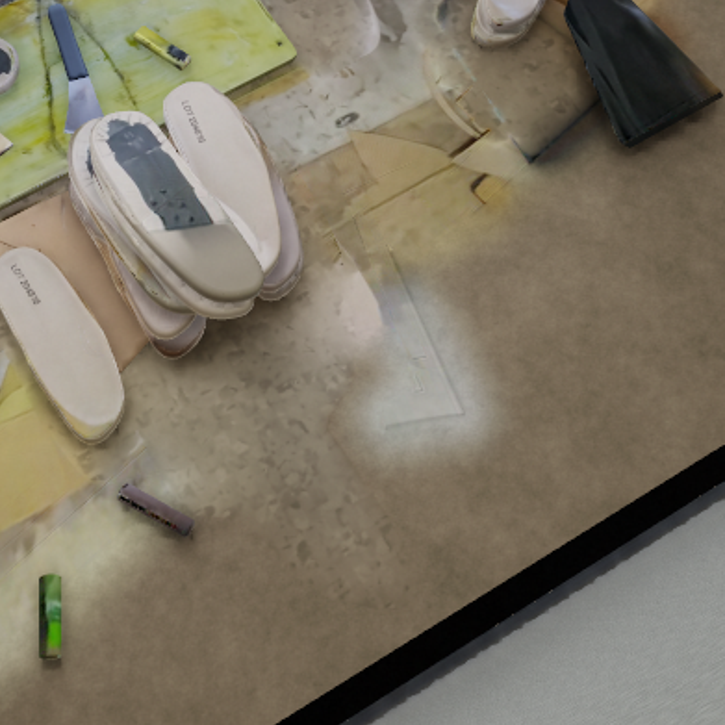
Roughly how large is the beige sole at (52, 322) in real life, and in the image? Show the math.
Physical span ≈ 25.3 cm
Endpoints: (14, 248), (109, 433)
Span in pixels = √((109 − 14)² + (433 − 248)²) = 208 px
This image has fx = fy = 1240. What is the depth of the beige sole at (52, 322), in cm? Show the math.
Distance = focal length × physical span ÷ span in pixels = 1240 × 25.3 ÷ 208 = 150.8 cm
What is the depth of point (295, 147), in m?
1.572
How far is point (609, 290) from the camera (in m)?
1.526
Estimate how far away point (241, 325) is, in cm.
147.5
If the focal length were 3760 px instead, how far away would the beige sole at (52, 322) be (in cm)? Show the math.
Distance = focal length × physical span ÷ span in pixels = 3760 × 25.3 ÷ 208 = 457.3 cm
